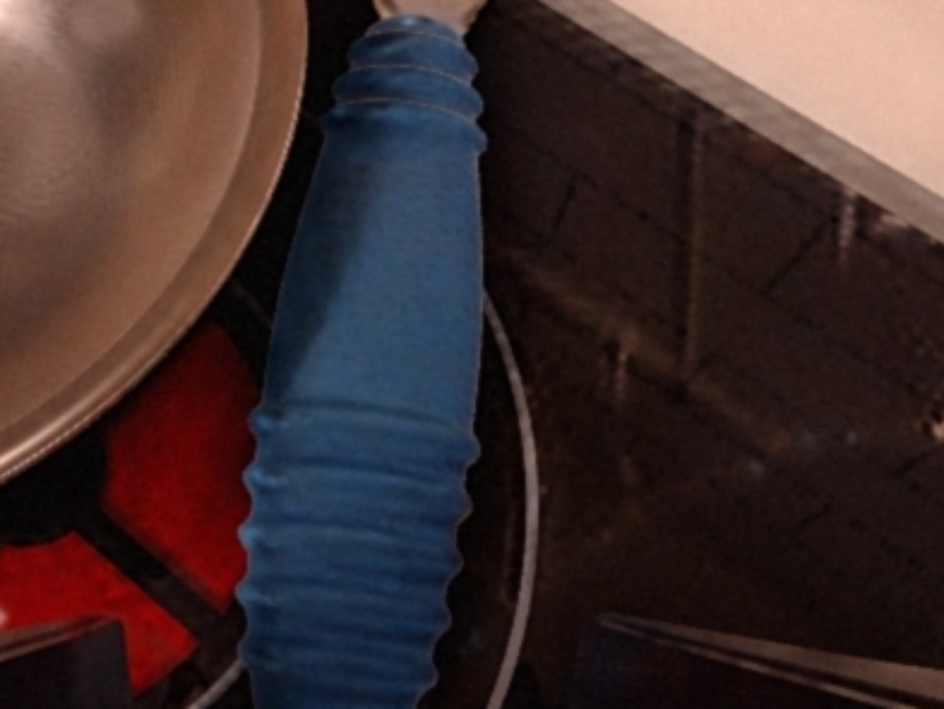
need to line the fingers up with pixel (760, 570), which way, left or right?
Answer: right
need to line the fingers up with pixel (505, 397), which way, left or right?
Answer: right
Given the gripper's current pointing direction, how far ahead of the fingertips is pixel (760, 570)? (in m) Just the number.
Answer: 0.020
What is the remaining forward travel for the fingers to reach pixel (505, 397)? (in m) Just the number.
Answer: 0.035
